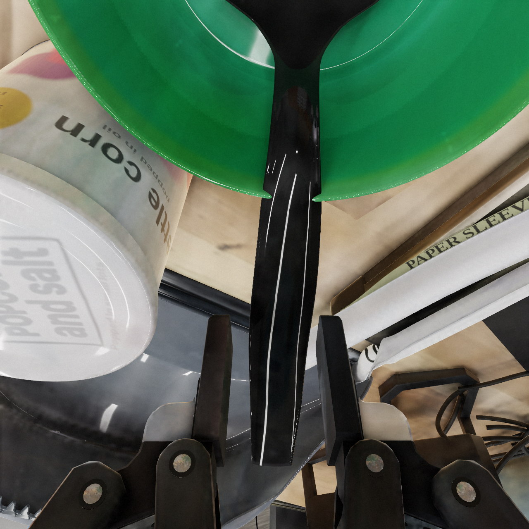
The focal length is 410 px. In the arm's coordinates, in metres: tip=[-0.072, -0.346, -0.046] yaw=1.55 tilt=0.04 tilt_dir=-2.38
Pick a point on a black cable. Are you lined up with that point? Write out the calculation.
Black cable: at (518, 447)
Spot straight below the gripper: (275, 316)
Gap right in the image ≈ 0.167 m
Gap up in the image ≈ -0.174 m
Image right, in the arm's axes = (cos(yaw), sin(yaw)) = (cos(1.55), sin(1.55)) = (0.021, 1.000)
Image up, in the arm's axes = (-sin(yaw), cos(yaw)) = (-1.000, 0.021)
Move = gap right × image right + gap up × image up = 0.167 × (0.021, 1.000) + (-0.174) × (-1.000, 0.021) = (0.178, 0.163) m
New position = tip + move = (-0.072, -0.346) + (0.178, 0.163) = (0.106, -0.183) m
Length of the move = √(0.178² + 0.163²) = 0.241 m
Lined up (within 0.02 m)? 0.241 ≥ 0.02, so no
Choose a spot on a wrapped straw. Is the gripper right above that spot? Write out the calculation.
Wrapped straw: at (407, 346)
Spot straight below the gripper: (275, 316)
Gap right in the image ≈ 0.064 m
Gap up in the image ≈ -0.060 m
Image right, in the arm's axes = (cos(yaw), sin(yaw)) = (cos(1.55), sin(1.55)) = (0.021, 1.000)
Image up, in the arm's axes = (-sin(yaw), cos(yaw)) = (-1.000, 0.021)
Move = gap right × image right + gap up × image up = 0.064 × (0.021, 1.000) + (-0.060) × (-1.000, 0.021) = (0.061, 0.063) m
New position = tip + move = (-0.072, -0.346) + (0.061, 0.063) = (-0.011, -0.283) m
Length of the move = √(0.061² + 0.063²) = 0.088 m
Lined up (within 0.02 m)? 0.088 ≥ 0.02, so no
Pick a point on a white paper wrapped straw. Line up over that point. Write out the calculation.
White paper wrapped straw: at (473, 255)
Spot straight below the gripper: (275, 316)
Gap right in the image ≈ 0.081 m
Gap up in the image ≈ -0.007 m (measured parallel to the ground, though from here the point appears above the landing spot)
Image right, in the arm's axes = (cos(yaw), sin(yaw)) = (cos(1.55), sin(1.55)) = (0.021, 1.000)
Image up, in the arm's axes = (-sin(yaw), cos(yaw)) = (-1.000, 0.021)
Move = gap right × image right + gap up × image up = 0.081 × (0.021, 1.000) + (-0.007) × (-1.000, 0.021) = (0.009, 0.081) m
New position = tip + move = (-0.072, -0.346) + (0.009, 0.081) = (-0.063, -0.265) m
Length of the move = √(0.009² + 0.081²) = 0.081 m
Lined up before the move (within 0.02 m)? 0.081 ≥ 0.02, so no
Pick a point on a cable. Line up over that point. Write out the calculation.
Cable: at (442, 411)
Spot straight below the gripper: (275, 316)
Gap right in the image ≈ 0.114 m
Gap up in the image ≈ -0.156 m
Image right, in the arm's axes = (cos(yaw), sin(yaw)) = (cos(1.55), sin(1.55)) = (0.021, 1.000)
Image up, in the arm's axes = (-sin(yaw), cos(yaw)) = (-1.000, 0.021)
Move = gap right × image right + gap up × image up = 0.114 × (0.021, 1.000) + (-0.156) × (-1.000, 0.021) = (0.158, 0.111) m
New position = tip + move = (-0.072, -0.346) + (0.158, 0.111) = (0.086, -0.235) m
Length of the move = √(0.158² + 0.111²) = 0.193 m
Lined up before the move (within 0.02 m)? 0.193 ≥ 0.02, so no
